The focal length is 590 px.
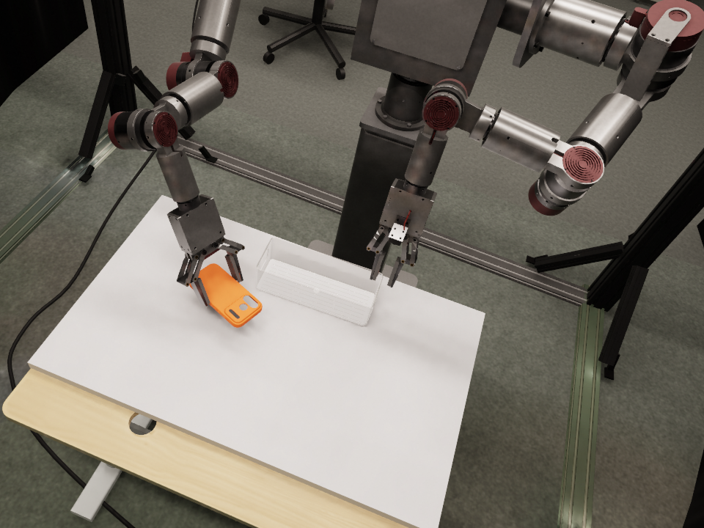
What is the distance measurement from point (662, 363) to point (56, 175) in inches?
93.35

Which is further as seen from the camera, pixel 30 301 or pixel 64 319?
pixel 30 301

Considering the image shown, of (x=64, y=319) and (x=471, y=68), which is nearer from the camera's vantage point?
(x=64, y=319)

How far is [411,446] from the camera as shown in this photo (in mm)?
1096

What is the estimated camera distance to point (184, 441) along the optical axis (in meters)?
1.043

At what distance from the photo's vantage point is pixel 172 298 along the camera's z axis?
1.203 metres

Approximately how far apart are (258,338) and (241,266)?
189 mm

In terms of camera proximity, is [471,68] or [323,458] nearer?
[323,458]

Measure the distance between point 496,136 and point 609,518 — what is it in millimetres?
1335

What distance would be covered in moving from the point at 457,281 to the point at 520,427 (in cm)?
58.2

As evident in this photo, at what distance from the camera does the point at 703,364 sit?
220.1cm

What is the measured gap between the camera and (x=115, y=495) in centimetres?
154.6

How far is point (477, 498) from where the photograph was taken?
1733 millimetres

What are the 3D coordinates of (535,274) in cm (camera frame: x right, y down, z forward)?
(70.3, 4.1, 230.9)

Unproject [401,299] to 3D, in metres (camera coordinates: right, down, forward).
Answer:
(0.108, 0.079, 1.308)

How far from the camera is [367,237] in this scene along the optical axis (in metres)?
1.682

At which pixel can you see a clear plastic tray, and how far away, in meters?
(349,294), 1.286 meters

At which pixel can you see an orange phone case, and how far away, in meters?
(225, 292), 1.162 meters

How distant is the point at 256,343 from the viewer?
3.844ft
